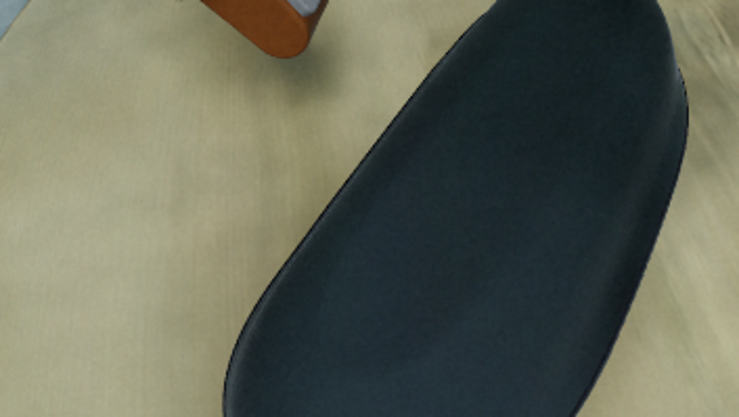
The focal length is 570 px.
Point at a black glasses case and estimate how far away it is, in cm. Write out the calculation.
Location: (580, 164)
Opposite edges: (329, 201), (590, 394)
Span in pixels = √((590 − 329)² + (394 − 201)²) = 325 px
Physical span ≈ 6.3 cm
Depth = focal length × physical span / span in pixels = 570 × 6.3 / 325 = 11.0 cm
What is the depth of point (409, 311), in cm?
8.7
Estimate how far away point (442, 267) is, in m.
0.09
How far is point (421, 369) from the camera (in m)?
0.08
